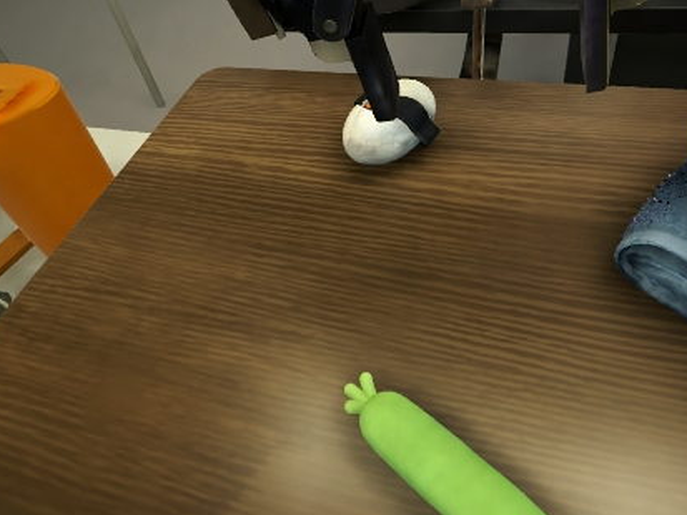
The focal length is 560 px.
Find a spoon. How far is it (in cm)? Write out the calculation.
Pixel: (488, 497)
Opposite edges: (426, 499), (472, 450)
Span in pixels = sqrt((472 - 426)^2 + (499 - 450)^2) = 67 px
True span ≈ 2.0 cm
Depth = focal length * true span / span in pixels = 560 * 2.0 / 67 = 16.7 cm
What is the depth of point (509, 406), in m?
0.200
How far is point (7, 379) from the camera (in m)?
0.238
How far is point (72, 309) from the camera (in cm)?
25.9
